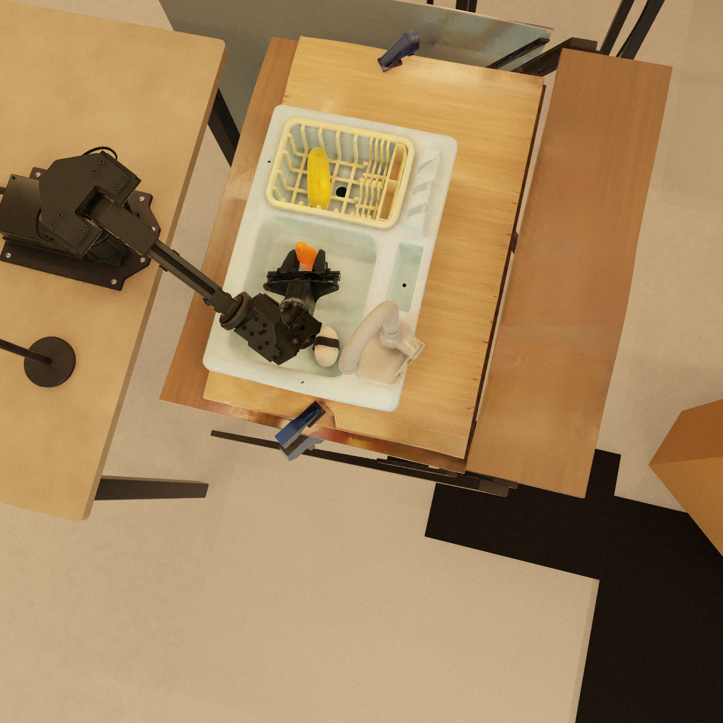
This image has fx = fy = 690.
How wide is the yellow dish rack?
About 0.185m.
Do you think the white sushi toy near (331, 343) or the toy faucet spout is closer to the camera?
The toy faucet spout.
